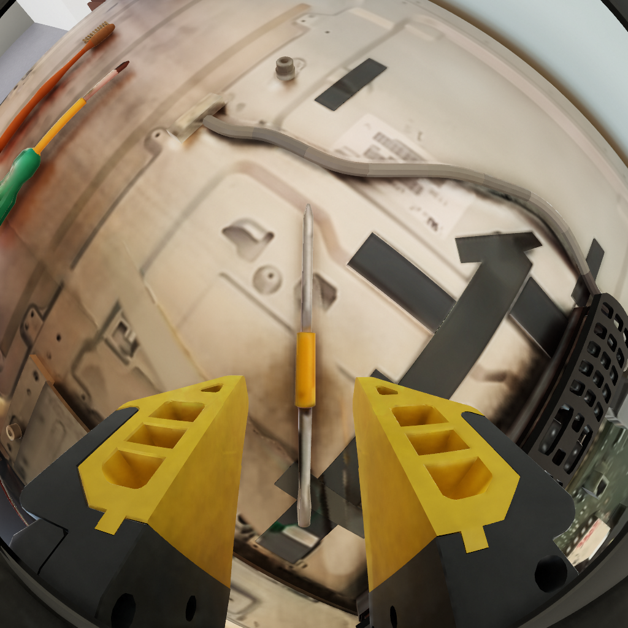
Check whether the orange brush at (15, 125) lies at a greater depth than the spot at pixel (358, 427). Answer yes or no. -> yes
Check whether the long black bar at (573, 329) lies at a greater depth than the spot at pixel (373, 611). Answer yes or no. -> yes
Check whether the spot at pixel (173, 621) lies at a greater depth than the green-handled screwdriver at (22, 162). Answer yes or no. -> no
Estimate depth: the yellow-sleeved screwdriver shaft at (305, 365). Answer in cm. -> 14.5 cm
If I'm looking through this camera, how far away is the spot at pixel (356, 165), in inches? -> 6.0 in
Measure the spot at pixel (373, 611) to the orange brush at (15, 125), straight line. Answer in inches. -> 16.0 in
